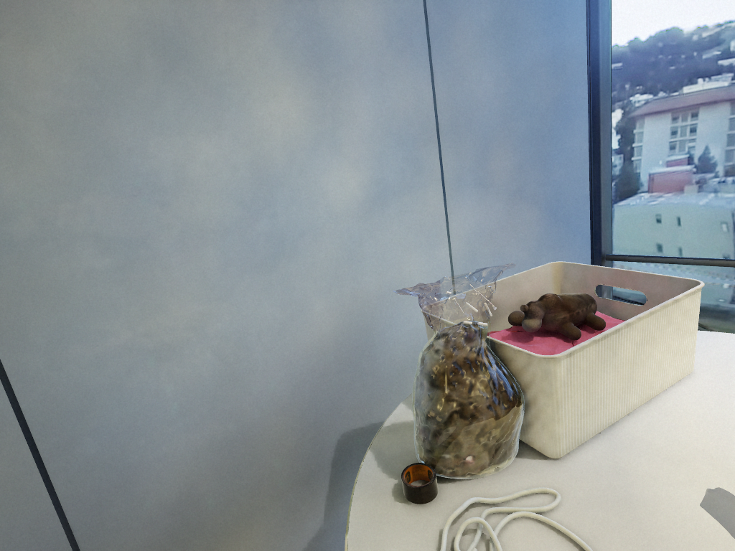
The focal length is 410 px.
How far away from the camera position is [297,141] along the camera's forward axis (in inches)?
32.48

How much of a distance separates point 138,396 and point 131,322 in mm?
125

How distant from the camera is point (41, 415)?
0.594 m

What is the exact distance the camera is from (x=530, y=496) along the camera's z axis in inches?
19.95

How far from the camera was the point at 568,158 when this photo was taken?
1.622 metres

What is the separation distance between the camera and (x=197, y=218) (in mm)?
711

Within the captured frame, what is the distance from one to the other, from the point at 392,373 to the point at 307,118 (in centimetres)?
65.1

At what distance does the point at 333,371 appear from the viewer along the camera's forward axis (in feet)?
3.085

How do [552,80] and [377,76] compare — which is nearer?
[377,76]

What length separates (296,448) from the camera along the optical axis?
89.3 centimetres

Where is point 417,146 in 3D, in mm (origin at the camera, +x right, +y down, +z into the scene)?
(128, -333, 1053)

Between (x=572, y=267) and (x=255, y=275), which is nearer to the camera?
(x=255, y=275)

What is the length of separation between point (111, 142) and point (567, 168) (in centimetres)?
156.4

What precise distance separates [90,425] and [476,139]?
1.142 metres

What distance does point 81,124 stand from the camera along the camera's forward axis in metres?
0.593

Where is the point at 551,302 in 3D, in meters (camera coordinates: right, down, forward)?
(0.316, 0.046, 0.701)
